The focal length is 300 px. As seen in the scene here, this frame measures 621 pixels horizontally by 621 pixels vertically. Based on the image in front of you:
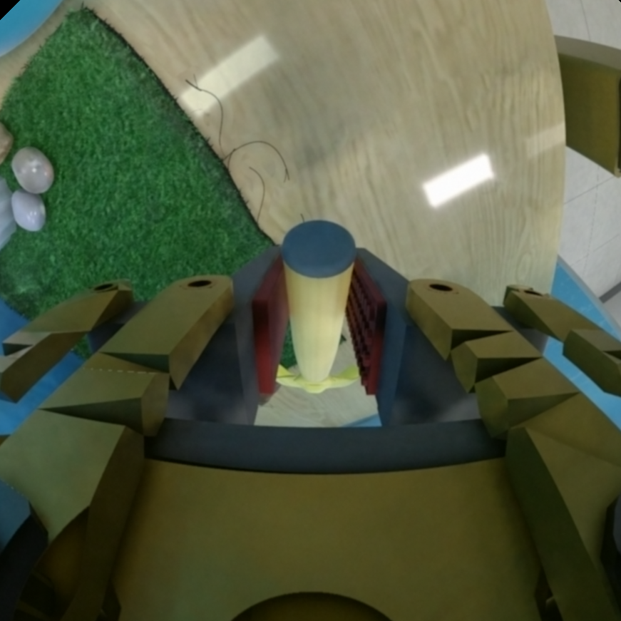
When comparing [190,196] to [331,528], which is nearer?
[331,528]

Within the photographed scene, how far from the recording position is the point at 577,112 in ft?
0.679

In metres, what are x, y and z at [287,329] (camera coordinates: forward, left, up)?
(0.377, 0.028, -0.023)

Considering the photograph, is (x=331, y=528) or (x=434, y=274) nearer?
(x=331, y=528)

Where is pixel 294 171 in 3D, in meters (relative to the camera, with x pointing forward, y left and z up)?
(0.240, 0.014, 0.118)

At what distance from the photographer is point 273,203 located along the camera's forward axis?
25.9 cm

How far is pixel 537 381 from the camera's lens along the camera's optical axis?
20 mm

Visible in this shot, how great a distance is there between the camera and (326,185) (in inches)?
10.01

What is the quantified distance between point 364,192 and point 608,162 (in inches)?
12.44

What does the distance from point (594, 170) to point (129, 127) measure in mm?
1965

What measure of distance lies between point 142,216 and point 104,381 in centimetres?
26.8

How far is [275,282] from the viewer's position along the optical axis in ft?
0.219

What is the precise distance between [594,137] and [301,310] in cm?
41.4

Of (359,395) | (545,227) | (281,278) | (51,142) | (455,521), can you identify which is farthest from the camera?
(359,395)

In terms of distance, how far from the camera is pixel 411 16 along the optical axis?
14.7cm

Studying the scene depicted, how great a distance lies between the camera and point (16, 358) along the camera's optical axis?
0.022 meters

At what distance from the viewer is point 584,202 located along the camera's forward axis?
115.4 cm

